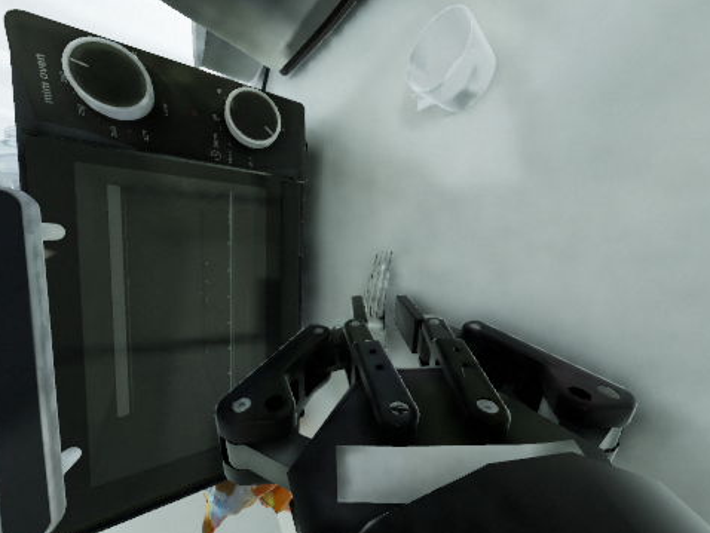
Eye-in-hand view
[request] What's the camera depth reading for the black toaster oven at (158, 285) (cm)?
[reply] 19
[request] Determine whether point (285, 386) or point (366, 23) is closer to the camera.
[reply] point (285, 386)
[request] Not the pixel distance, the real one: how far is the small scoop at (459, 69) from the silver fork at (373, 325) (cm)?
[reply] 15
